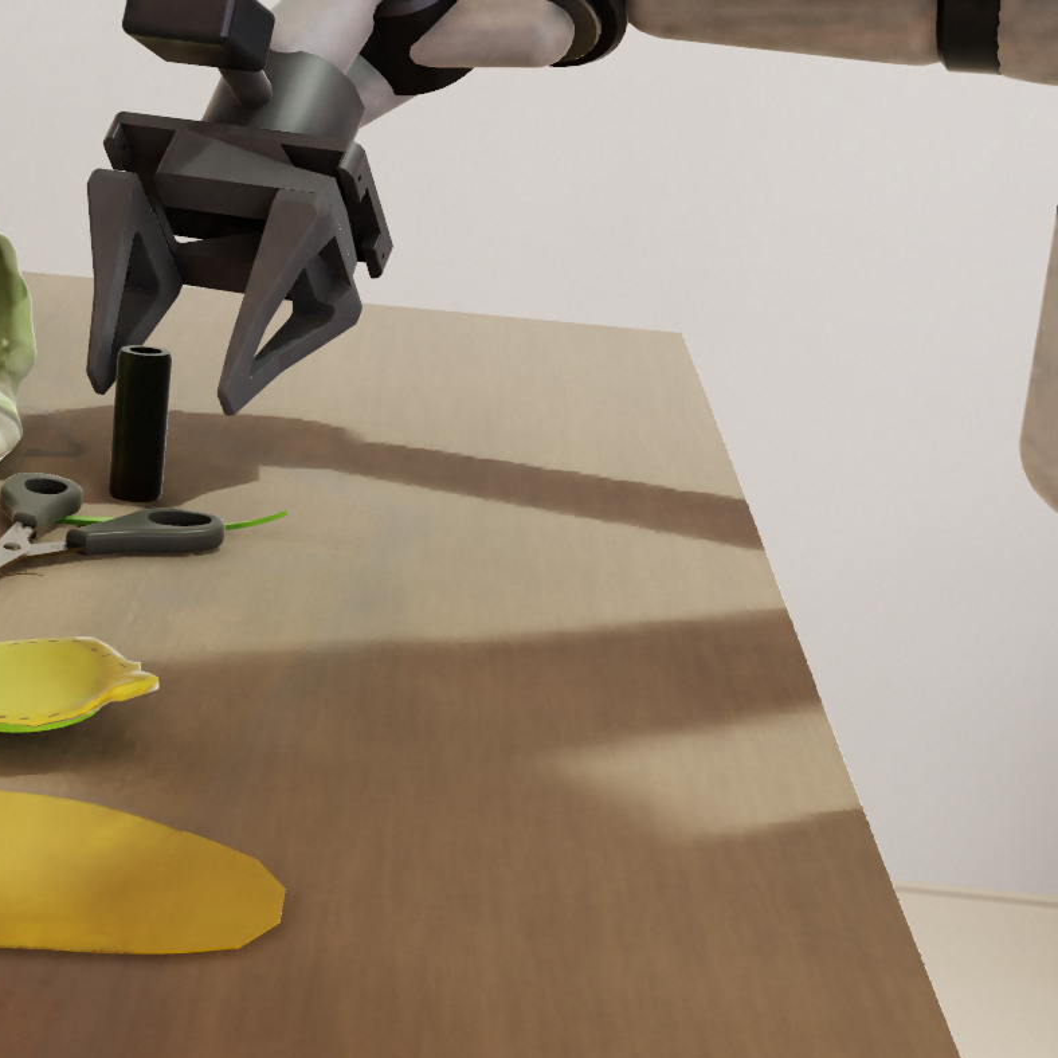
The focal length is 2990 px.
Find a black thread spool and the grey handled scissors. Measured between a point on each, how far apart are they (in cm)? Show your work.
Black thread spool: at (153, 379), depth ≈ 107.4 cm
Grey handled scissors: at (55, 501), depth ≈ 103.9 cm
Gap across the image ≈ 5.7 cm
Depth gap = 107.4 - 103.9 = 3.5 cm
Distance = √(gap across the image² + depth gap²) = √(5.7² + 3.5²) = 6.7 cm
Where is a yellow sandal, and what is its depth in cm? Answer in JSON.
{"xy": [24, 686], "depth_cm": 81.9}
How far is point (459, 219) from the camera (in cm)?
280.4
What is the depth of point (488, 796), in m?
0.810
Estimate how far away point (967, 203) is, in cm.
276.1
